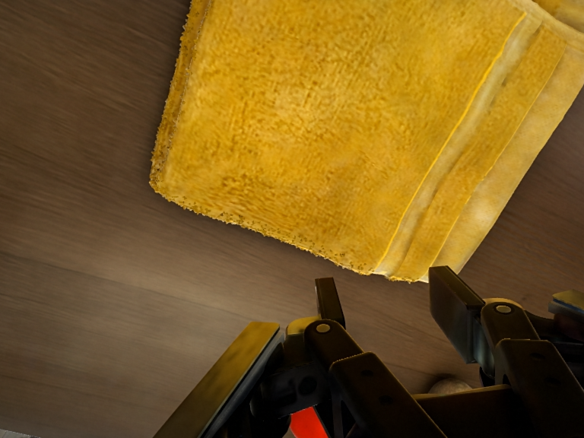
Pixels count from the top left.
What's the camera depth reading for the spot at (89, 26)?

18.8 centimeters

For the log: distance between the spot at (429, 360) and the spot at (89, 26)?

29.0 centimeters

What's the distance to the spot at (429, 360) from the camera position?

29.2 centimeters

The spot at (348, 10) vs the spot at (424, 325): is the first one farther from the camera? Answer yes or no.

no

Given 35 centimeters, is the spot at (76, 338) nearer the camera than that? Answer yes or no.

yes

I want to know how far the spot at (348, 10) is from the spot at (323, 181).

7.8 centimeters

